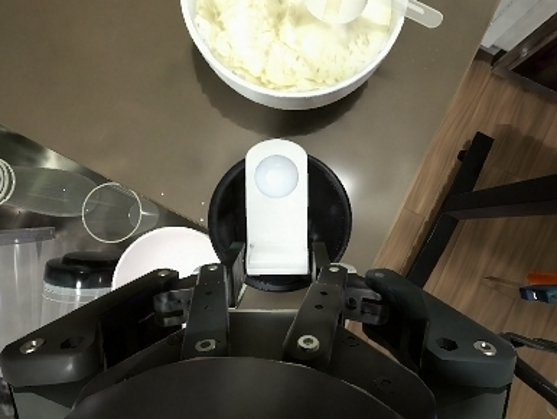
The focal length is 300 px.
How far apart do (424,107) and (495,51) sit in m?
1.29

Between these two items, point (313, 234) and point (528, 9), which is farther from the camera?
point (528, 9)

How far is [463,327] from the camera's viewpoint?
8.6 cm

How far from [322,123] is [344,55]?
65mm

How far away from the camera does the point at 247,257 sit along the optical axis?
16.6 cm

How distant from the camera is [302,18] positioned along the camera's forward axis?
229 mm

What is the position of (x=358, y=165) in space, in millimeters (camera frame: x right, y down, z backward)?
(76, -41, -273)

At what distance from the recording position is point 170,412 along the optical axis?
0.04 m

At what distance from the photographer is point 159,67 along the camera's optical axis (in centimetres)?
29.0

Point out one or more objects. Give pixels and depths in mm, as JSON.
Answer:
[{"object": "bottle lid", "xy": [270, 208], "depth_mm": 167}, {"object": "drinking glass", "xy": [123, 211], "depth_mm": 465}]

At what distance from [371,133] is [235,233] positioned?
16.7 centimetres

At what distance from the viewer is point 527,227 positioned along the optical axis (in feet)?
3.76

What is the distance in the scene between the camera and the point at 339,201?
7.52 inches

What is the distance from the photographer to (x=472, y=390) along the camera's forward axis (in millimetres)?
75

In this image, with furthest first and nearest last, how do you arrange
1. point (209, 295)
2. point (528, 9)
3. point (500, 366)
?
point (528, 9)
point (209, 295)
point (500, 366)

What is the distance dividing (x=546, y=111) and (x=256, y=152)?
5.075 feet

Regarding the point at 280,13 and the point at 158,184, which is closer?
the point at 280,13

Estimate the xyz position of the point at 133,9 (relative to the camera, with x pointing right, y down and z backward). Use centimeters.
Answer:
(-13.6, -19.1, -29.5)
